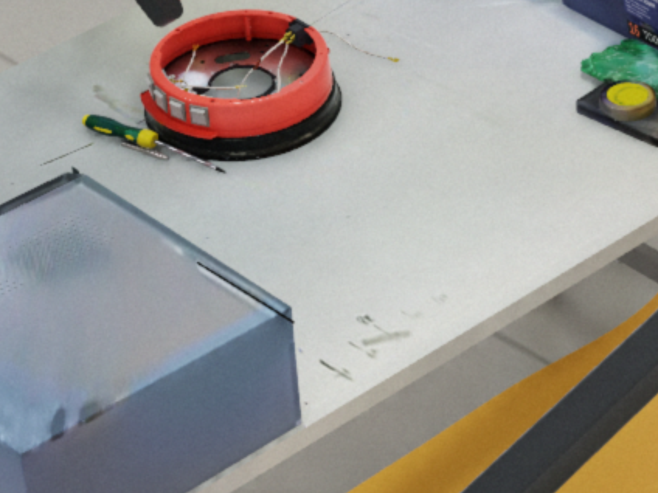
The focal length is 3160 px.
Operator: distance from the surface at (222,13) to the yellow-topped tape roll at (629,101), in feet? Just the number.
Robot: 1.7
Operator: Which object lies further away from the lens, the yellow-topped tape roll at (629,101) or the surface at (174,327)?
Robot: yellow-topped tape roll at (629,101)
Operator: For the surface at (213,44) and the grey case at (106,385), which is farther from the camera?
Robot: surface at (213,44)
